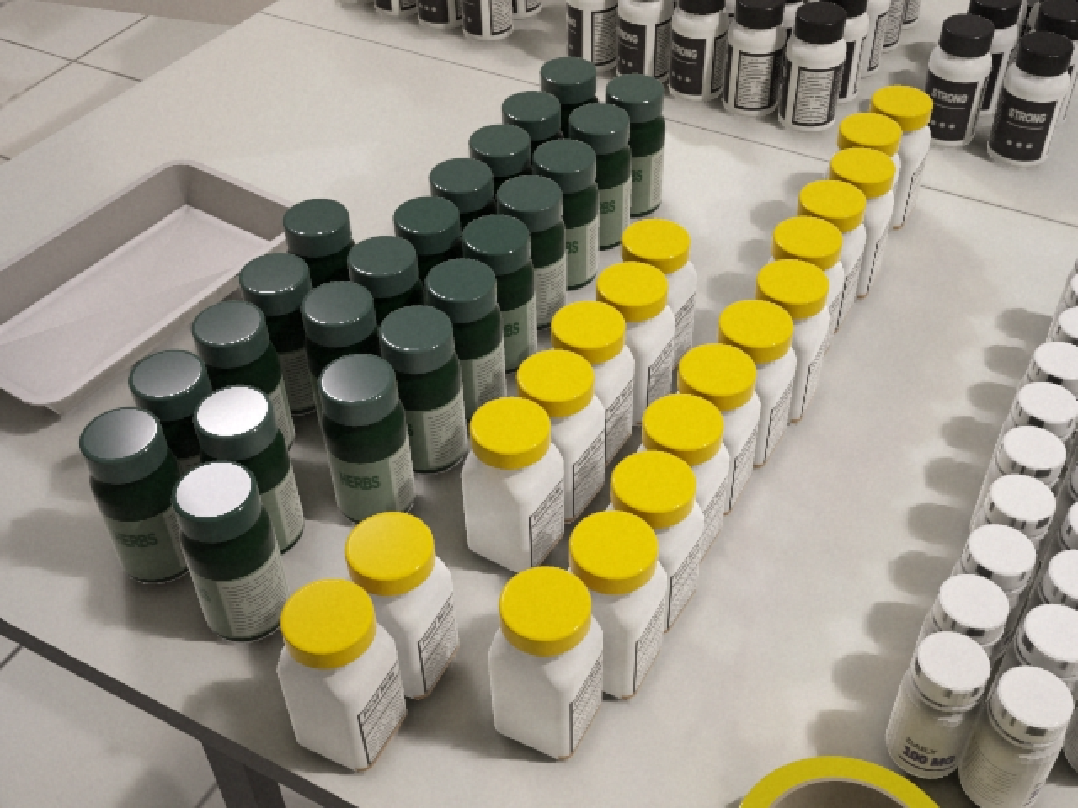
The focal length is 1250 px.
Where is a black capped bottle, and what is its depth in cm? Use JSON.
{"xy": [950, 78], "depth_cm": 101.1}
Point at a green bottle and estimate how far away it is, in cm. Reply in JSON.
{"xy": [152, 472], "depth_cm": 68.4}
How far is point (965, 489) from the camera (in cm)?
77.8
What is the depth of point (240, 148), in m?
1.08
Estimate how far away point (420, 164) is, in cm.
105.7
